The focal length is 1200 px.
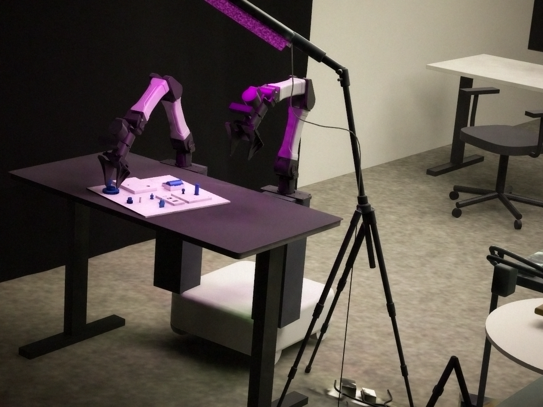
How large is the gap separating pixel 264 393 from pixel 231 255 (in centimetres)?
67.7

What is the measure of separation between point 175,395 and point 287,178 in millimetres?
935

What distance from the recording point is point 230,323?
4845 millimetres

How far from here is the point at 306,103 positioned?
14.911 feet

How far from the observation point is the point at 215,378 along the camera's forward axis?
4.78 metres

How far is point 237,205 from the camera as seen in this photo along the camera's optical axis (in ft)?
14.58

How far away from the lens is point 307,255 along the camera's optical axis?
624.7 cm

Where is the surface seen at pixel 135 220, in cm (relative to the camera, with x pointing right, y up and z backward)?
(-47.9, -5.9, -423.7)

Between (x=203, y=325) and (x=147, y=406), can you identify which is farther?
(x=203, y=325)

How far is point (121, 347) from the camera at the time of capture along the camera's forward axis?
499.3 centimetres

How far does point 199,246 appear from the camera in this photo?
500.9 centimetres

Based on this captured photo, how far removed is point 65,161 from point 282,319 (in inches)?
42.40

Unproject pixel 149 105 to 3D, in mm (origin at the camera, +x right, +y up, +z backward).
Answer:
(-458, 370, -4537)

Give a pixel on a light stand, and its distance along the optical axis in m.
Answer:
(272, 34), 4.180 m

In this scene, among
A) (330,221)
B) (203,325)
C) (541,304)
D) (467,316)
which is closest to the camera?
(541,304)

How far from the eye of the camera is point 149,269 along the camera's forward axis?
19.292ft

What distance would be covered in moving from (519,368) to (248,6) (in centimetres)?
199.7

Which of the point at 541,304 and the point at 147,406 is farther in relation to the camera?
the point at 147,406
